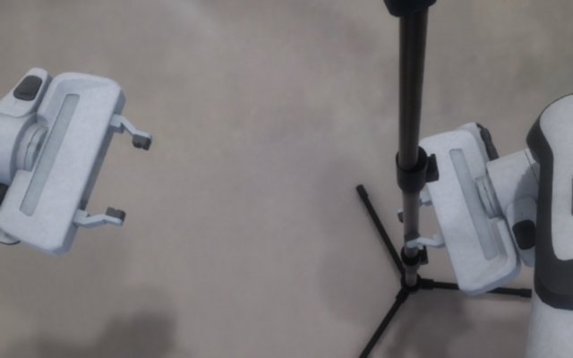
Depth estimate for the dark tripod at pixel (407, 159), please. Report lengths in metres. 0.55 m.
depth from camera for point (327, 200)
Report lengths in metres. 1.24 m.
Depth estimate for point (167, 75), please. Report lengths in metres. 1.41 m.
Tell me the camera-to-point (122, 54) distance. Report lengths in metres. 1.46 m.
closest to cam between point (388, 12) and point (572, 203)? Point (572, 203).
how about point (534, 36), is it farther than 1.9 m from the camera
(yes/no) No.
